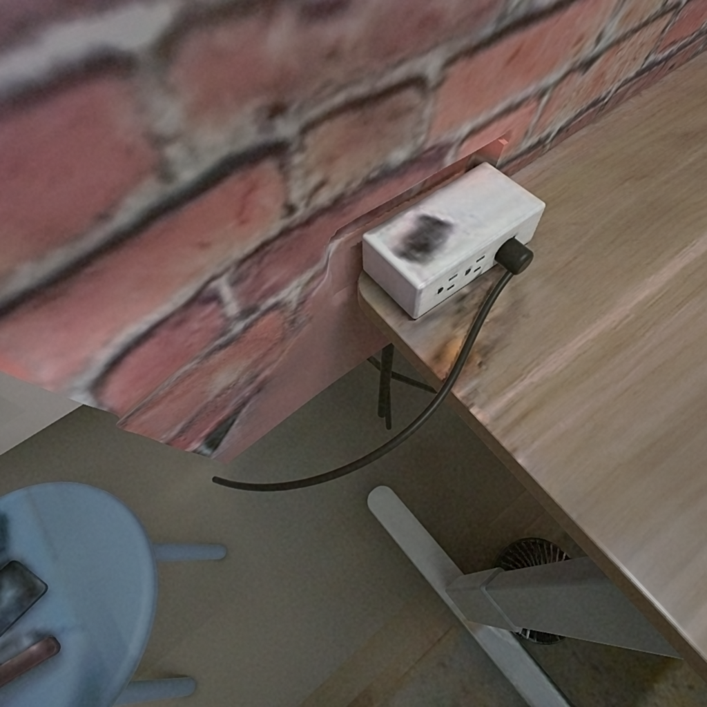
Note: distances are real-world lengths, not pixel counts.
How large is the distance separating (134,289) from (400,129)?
0.609 feet

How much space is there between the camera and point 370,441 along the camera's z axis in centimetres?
122.0

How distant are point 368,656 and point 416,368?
0.896 meters

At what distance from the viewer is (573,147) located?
1.553ft

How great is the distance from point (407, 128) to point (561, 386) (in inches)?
8.56

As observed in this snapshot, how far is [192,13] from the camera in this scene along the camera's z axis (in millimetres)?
160

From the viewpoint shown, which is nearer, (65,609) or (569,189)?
(569,189)

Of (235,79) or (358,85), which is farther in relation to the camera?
(358,85)

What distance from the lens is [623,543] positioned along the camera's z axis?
291 millimetres

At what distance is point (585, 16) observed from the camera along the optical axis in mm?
310

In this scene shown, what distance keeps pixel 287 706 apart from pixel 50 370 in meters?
1.030

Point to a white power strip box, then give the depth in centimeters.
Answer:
[468, 236], 35.5 centimeters

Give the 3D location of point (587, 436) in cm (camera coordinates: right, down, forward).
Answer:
(16.9, 6.0, 32.5)

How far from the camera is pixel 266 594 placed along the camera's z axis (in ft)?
3.447

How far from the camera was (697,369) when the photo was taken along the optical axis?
34.8 centimetres

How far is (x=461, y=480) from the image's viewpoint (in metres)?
1.165

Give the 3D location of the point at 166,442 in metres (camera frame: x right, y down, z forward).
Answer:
(-0.167, 0.080, 0.401)

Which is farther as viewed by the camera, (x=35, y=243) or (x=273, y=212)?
(x=273, y=212)
